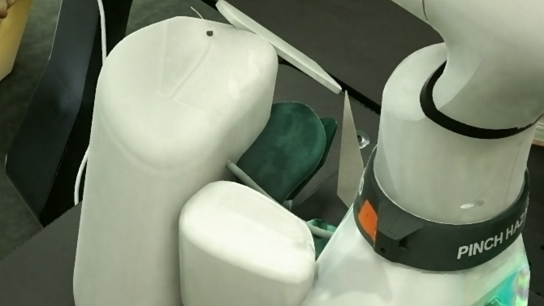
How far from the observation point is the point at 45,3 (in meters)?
2.976

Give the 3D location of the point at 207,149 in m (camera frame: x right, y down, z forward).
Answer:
(-0.049, -0.002, 1.281)

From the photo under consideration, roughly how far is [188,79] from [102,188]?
10.8cm

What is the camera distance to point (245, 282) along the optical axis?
4.095 feet

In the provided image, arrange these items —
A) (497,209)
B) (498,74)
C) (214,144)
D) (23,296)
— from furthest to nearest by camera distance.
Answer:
(23,296), (214,144), (497,209), (498,74)

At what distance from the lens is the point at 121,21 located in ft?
8.227

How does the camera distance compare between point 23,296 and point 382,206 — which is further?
point 23,296

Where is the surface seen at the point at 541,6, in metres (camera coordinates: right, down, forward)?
(0.164, -0.089, 1.031)

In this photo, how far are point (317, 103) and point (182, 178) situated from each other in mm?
343

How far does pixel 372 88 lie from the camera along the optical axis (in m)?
1.701

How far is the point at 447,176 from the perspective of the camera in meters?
1.174

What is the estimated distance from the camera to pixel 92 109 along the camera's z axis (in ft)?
8.195

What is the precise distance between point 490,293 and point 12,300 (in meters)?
0.400

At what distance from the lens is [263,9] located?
179.1 cm

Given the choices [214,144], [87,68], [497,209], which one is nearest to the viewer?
[497,209]

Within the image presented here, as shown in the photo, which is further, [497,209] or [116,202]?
[116,202]

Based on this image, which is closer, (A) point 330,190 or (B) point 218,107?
(B) point 218,107

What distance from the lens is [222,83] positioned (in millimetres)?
1320

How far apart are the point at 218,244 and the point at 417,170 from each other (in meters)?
0.164

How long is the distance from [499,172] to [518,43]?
0.513 feet

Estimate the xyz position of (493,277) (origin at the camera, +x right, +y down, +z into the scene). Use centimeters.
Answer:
(16.2, 9.1, 124.2)

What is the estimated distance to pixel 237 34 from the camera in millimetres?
1364

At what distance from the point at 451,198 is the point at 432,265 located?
0.057 meters
